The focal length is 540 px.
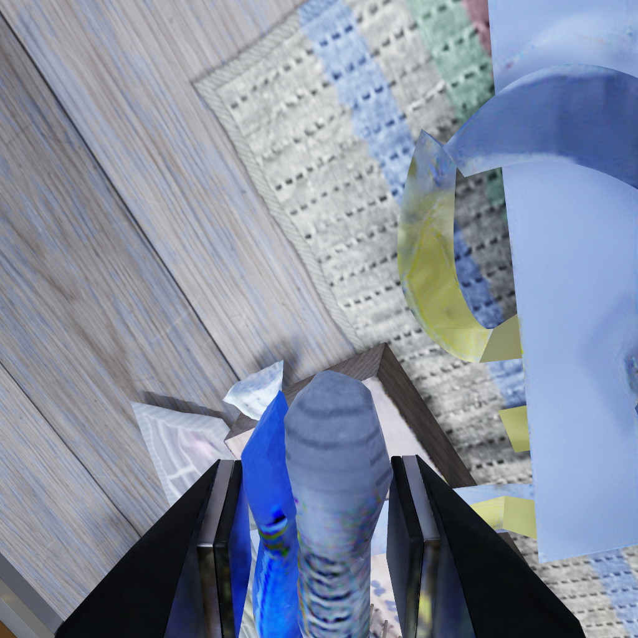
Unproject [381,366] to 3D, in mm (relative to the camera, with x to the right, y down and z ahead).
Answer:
(22, 16, 184)

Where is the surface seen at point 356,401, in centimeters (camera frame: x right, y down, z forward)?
(0.7, 1.4, 9.3)

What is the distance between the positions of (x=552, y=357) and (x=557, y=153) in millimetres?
54

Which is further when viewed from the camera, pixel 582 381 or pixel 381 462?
pixel 582 381

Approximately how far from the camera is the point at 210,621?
92 millimetres

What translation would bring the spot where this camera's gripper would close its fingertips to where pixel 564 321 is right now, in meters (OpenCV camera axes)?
(0.065, -0.038, 0.032)

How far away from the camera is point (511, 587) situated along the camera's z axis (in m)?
0.07

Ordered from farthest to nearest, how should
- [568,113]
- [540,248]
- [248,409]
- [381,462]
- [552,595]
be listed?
1. [248,409]
2. [540,248]
3. [568,113]
4. [381,462]
5. [552,595]

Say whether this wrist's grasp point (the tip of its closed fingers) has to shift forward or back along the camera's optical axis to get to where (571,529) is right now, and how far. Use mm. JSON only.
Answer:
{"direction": "forward", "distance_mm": 43}

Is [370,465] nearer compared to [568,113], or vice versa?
[370,465]

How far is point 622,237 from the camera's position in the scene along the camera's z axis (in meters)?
0.14

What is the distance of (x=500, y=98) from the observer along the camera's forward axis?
0.395ft

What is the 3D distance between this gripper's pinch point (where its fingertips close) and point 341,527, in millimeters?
15

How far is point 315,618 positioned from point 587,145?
11.2cm

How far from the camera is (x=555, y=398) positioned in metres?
0.14

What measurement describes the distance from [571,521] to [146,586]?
0.12 meters

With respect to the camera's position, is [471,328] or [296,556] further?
[471,328]

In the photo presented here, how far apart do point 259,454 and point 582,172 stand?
10.6 cm

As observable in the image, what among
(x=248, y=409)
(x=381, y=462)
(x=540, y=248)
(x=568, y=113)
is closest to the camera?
(x=381, y=462)

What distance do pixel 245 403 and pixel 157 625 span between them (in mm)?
124

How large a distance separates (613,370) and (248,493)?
10.5cm

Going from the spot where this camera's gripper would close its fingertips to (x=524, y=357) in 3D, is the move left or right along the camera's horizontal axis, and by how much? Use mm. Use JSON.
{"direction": "right", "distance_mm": 54}

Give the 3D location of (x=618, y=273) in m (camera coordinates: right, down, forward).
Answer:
(0.078, -0.012, 0.139)

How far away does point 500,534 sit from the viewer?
21.5 cm

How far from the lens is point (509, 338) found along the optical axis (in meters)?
0.18

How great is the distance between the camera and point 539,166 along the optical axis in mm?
134

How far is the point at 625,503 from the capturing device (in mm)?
151
